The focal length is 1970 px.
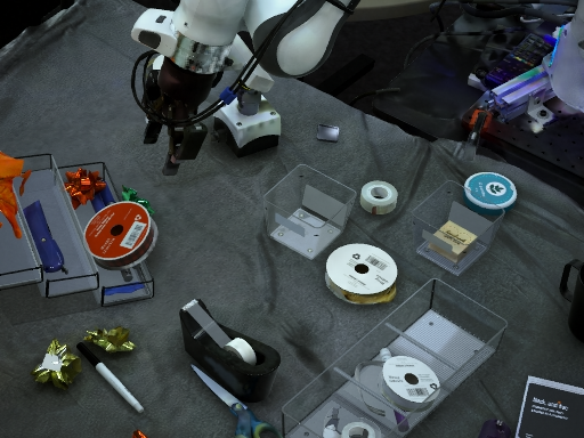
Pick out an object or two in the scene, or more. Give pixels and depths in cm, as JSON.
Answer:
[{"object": "ribbon spool", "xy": [112, 235], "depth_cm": 271.7}, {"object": "black tape dispenser", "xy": [241, 374], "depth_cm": 253.7}, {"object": "clear bin", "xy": [473, 205], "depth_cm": 280.8}, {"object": "clear container", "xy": [307, 230], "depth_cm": 273.5}, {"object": "orange cloth", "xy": [6, 185], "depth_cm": 266.4}]

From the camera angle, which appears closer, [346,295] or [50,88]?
[346,295]

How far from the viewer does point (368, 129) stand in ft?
9.844

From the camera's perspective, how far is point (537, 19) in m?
3.170

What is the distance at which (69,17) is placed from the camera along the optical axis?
3.138 meters

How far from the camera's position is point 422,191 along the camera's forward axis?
290.8 centimetres

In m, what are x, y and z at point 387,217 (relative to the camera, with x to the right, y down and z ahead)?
(0.138, -0.002, 2.857)

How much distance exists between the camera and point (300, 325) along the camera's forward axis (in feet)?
8.821

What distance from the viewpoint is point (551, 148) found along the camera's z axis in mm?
2980

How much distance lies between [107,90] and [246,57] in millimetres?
393

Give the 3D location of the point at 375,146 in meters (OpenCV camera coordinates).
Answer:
(0.126, -0.109, 2.972)

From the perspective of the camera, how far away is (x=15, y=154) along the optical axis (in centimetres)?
289.5

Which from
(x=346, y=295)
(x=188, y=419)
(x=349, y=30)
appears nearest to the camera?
(x=188, y=419)

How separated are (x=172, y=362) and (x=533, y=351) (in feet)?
1.612

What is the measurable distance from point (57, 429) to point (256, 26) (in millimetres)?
579

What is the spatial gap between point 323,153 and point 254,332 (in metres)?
0.389

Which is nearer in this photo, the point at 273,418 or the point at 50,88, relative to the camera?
the point at 273,418

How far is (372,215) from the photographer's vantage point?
286.4cm
